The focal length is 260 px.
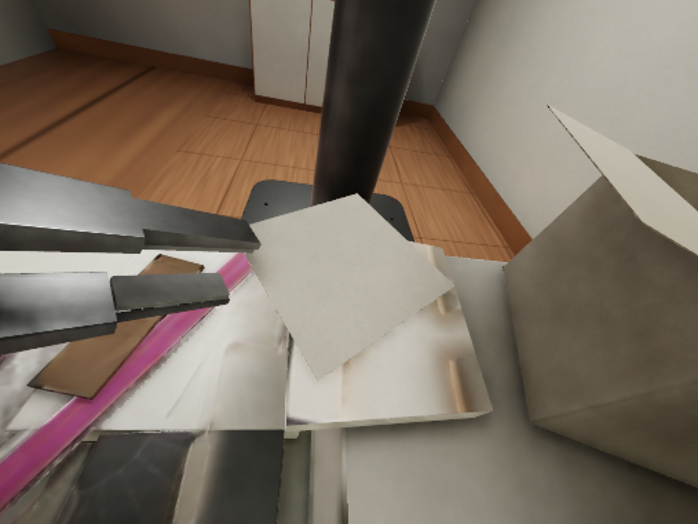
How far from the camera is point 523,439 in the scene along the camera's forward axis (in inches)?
5.26

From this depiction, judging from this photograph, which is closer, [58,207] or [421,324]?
[58,207]

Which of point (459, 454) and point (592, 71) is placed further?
point (592, 71)

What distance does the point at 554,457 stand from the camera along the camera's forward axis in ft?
0.43

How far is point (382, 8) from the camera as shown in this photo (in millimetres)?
350

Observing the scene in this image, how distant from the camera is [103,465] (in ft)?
0.59

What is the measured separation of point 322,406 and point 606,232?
0.512ft

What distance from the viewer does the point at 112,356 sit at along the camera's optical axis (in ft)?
0.68

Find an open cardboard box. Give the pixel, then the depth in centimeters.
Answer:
(662, 346), 9.5 centimeters

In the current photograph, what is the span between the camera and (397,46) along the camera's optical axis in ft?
1.27

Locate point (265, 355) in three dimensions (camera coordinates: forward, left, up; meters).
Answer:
(0.246, 0.080, -0.085)

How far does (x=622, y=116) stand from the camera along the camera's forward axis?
114.0cm

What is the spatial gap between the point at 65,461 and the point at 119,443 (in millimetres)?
34

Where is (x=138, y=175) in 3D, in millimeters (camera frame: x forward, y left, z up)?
(1406, 1210, 499)

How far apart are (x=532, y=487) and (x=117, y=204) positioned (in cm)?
20.1

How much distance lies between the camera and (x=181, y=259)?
0.916 ft

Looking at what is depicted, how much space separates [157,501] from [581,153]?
1840 mm

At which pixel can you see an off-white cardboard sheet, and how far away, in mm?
(364, 273), 154 mm

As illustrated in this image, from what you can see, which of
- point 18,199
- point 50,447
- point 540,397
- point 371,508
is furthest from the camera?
point 50,447
